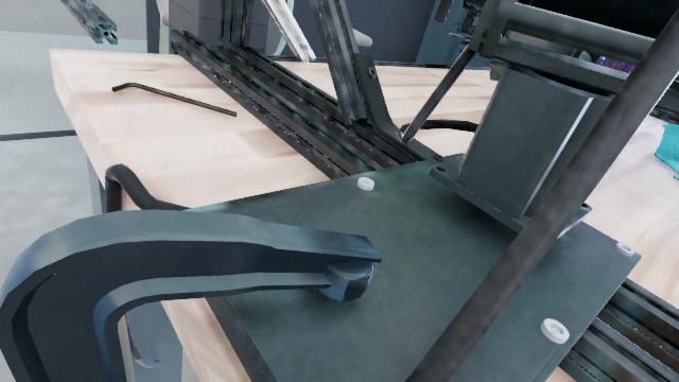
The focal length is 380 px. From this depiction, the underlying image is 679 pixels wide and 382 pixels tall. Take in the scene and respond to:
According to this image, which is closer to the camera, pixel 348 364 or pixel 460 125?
pixel 348 364

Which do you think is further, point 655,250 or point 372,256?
point 655,250

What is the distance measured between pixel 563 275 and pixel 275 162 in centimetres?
17.8

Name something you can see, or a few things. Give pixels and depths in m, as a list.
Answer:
- thin bent rod (123, 85): 0.294 m

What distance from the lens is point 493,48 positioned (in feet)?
0.497

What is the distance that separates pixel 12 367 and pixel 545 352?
15.7cm

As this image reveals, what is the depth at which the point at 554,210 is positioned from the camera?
0.073m

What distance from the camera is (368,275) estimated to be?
0.397 feet

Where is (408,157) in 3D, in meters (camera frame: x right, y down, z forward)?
(0.049, -0.024, 0.265)

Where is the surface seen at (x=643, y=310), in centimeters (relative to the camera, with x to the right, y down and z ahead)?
(14.4, 5.7, 17.8)

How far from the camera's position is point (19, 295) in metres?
0.081

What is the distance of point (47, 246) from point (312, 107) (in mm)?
278

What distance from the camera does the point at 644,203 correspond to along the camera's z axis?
35.6 cm

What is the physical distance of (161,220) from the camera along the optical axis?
0.091 meters

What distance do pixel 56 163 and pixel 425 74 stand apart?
1.549 m

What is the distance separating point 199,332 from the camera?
14.6 cm

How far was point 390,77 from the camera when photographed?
0.552 m

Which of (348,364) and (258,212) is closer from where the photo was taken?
(348,364)
